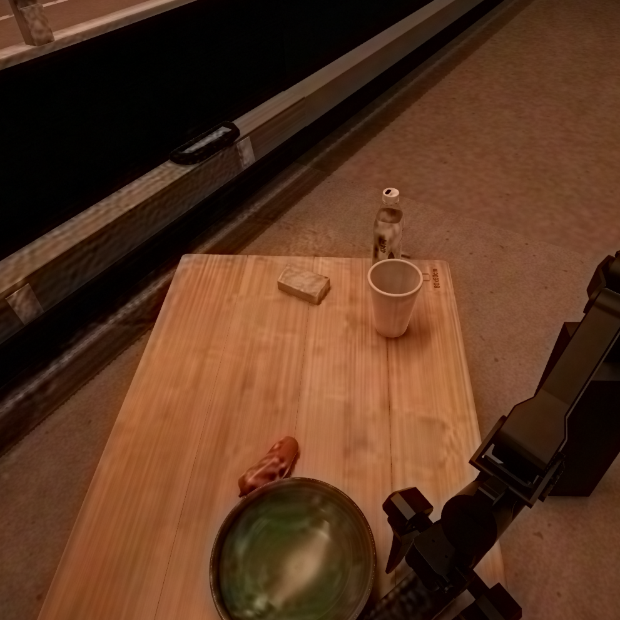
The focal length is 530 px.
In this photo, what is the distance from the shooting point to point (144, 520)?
784mm

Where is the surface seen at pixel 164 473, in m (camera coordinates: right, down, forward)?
(-0.220, 0.248, 0.832)

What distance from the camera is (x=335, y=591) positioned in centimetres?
69.2

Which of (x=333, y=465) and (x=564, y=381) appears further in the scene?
(x=333, y=465)

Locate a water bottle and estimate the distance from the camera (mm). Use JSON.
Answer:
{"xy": [390, 227], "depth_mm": 990}

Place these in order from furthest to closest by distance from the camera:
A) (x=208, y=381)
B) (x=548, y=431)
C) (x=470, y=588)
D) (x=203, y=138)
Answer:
(x=203, y=138), (x=208, y=381), (x=470, y=588), (x=548, y=431)

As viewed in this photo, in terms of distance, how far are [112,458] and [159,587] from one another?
217 mm

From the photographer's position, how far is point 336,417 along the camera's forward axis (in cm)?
88.3

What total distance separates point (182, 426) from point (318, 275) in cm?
40.0

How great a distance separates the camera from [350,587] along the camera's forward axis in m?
0.689

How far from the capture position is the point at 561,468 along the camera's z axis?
56.3 centimetres

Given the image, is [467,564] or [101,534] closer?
[467,564]

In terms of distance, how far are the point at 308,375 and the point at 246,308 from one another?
0.212 meters

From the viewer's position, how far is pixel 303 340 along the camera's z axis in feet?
3.291

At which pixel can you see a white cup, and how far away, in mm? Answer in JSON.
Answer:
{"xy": [396, 291], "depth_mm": 995}

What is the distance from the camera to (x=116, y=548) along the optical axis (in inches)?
29.93

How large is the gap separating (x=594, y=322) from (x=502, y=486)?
207 mm

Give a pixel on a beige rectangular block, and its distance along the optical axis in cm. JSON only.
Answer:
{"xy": [306, 290], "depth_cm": 106.1}

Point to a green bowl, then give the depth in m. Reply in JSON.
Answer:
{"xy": [271, 552], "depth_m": 0.733}

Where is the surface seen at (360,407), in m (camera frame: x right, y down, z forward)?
(0.085, 0.164, 0.894)

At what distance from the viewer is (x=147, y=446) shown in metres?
0.866
